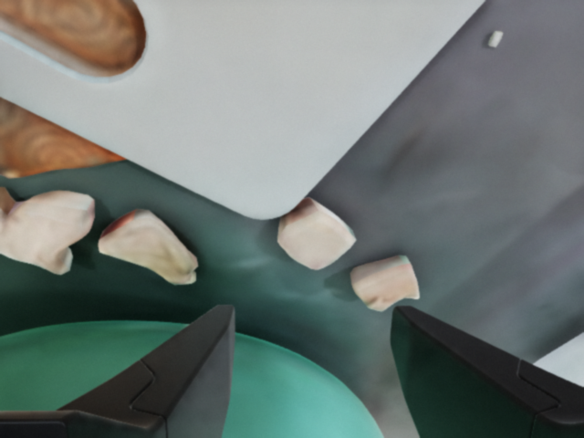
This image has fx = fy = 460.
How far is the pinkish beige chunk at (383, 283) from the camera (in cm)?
18.1
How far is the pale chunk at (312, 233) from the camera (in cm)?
16.3
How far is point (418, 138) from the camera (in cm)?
14.7
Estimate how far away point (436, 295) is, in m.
0.201
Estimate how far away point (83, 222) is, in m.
0.147
